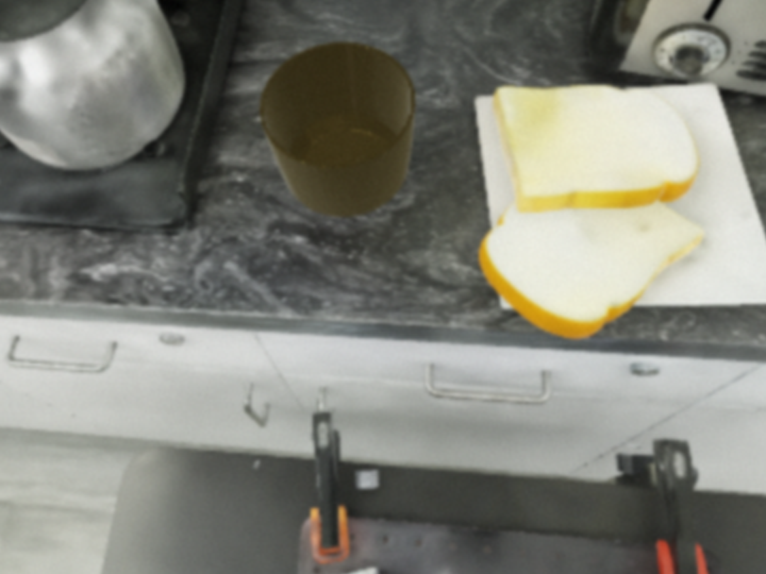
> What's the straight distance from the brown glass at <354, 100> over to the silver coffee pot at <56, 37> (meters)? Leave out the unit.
0.223
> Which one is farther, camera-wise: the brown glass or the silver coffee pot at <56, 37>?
brown glass
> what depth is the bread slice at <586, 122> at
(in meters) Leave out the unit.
0.481
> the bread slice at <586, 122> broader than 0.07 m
yes
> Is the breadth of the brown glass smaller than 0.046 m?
no
